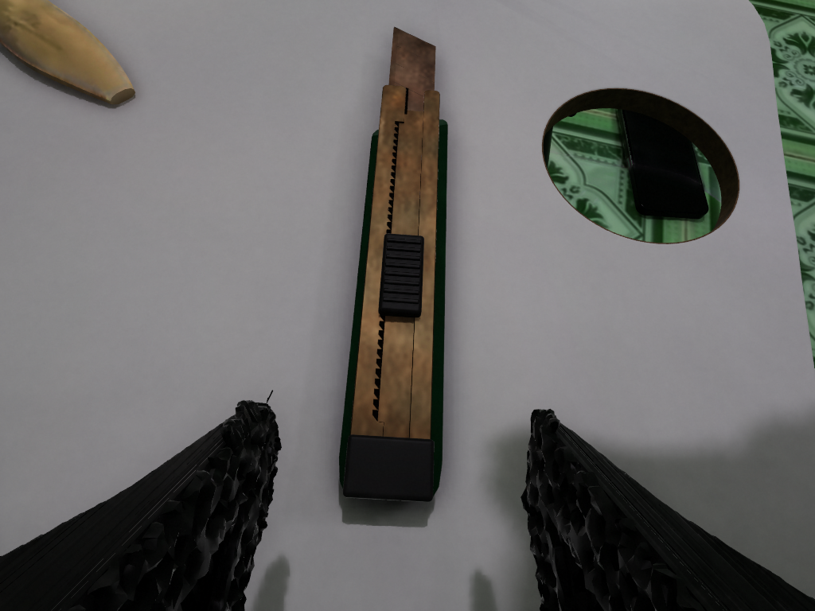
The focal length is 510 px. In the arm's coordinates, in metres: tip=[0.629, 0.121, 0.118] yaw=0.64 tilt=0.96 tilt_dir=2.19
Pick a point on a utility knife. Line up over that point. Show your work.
Utility knife: at (406, 245)
Where the gripper would land: (393, 463)
Error right in the picture ≈ 0.001 m
Error up in the picture ≈ 0.067 m
Picture right, in the arm's axes = (cos(yaw), sin(yaw)) = (cos(0.64), sin(0.64)) = (0.802, 0.597)
Picture up, in the arm's axes = (-sin(yaw), cos(yaw)) = (-0.597, 0.802)
Move = error right × picture right + error up × picture up = 0.001 × (0.802, 0.597) + 0.067 × (-0.597, 0.802) = (-0.039, 0.054) m
New position = tip + move = (0.629, 0.121) + (-0.039, 0.054) = (0.590, 0.175) m
Length of the move = √((-0.039)² + 0.054²) = 0.067 m
Lined up already (within 0.02 m)? 0.067 ≥ 0.02, so no
